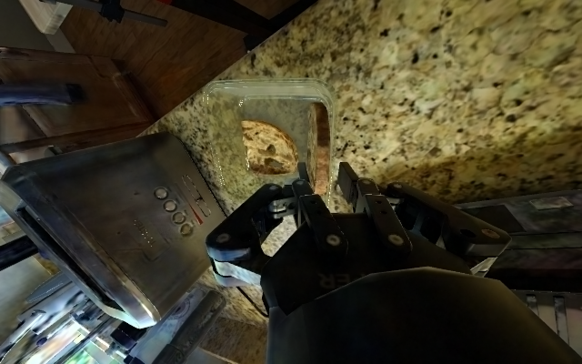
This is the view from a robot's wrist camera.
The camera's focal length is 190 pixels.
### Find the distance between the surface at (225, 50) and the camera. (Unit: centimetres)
116.6

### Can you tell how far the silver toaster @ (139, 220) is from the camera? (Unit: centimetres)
25.7

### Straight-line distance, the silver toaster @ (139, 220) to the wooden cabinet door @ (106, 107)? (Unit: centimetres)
165.7

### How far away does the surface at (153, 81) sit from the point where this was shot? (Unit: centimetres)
149.9

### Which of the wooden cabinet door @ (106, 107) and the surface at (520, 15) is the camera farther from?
wooden cabinet door @ (106, 107)

